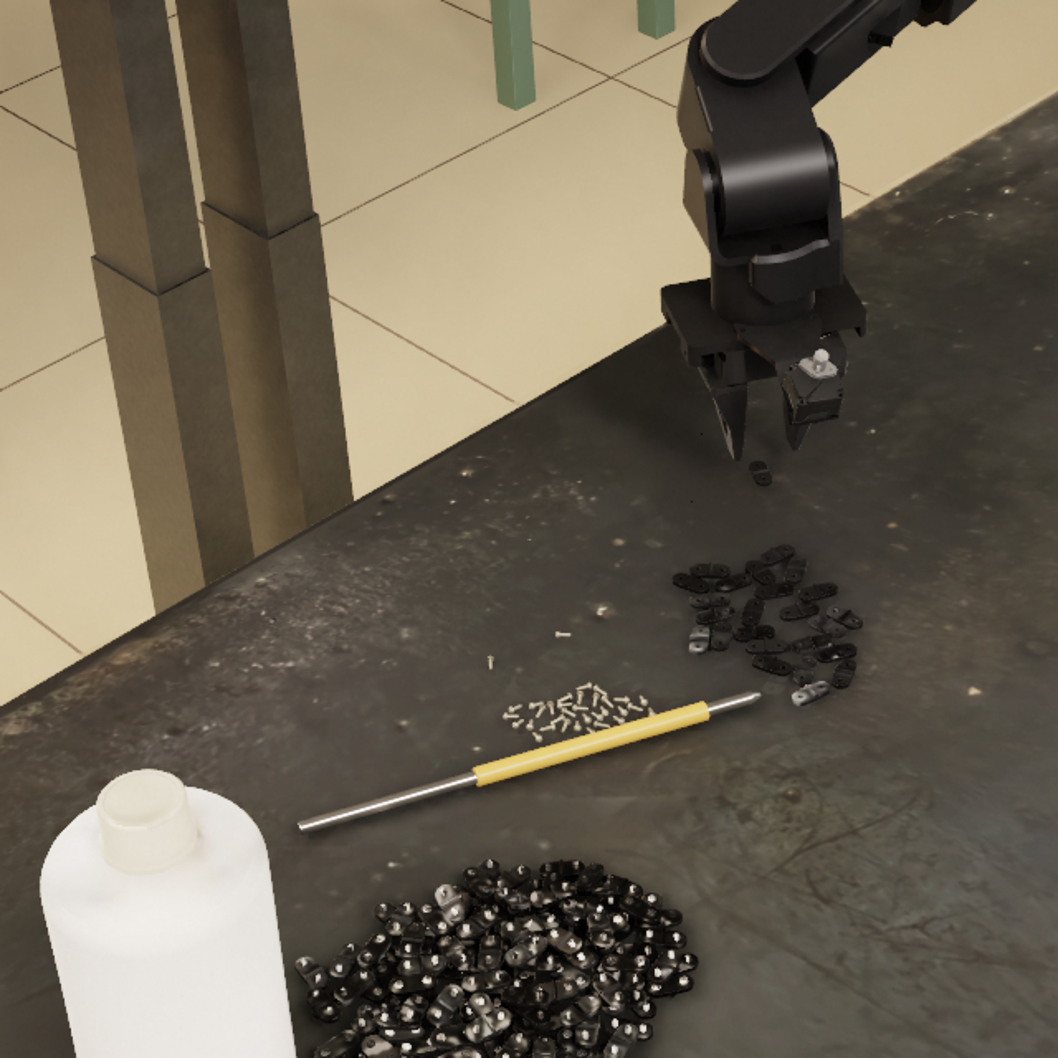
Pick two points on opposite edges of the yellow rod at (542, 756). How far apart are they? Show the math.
Actual size ~ 24.9 cm
Edges: (297, 828), (760, 694)
Size in the image = sqrt((760 - 297)**2 + (828 - 694)**2) = 482 px
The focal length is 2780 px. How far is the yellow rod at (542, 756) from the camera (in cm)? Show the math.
Distance = focal length * actual size / size in the image = 2780 * 24.9 / 482 = 143.6 cm
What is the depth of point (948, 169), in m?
1.859
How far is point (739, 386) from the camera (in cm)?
151.8
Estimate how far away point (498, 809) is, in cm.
139.4
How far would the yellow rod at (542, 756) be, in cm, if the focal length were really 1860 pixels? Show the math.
Distance = focal length * actual size / size in the image = 1860 * 24.9 / 482 = 96.1 cm
